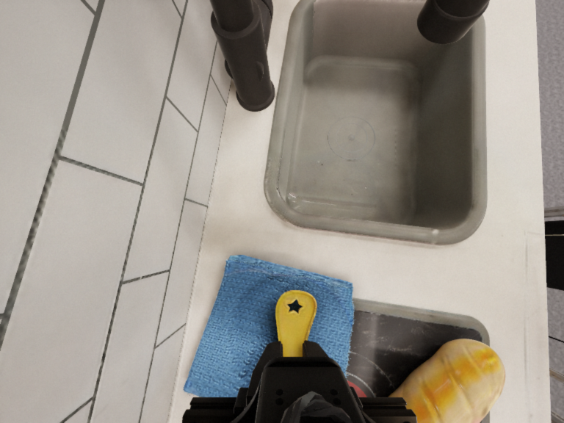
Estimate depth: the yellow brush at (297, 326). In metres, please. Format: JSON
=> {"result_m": 0.136}
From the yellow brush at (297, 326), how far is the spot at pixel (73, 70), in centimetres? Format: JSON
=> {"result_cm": 16.8}
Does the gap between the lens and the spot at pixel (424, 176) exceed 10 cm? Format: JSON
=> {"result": true}
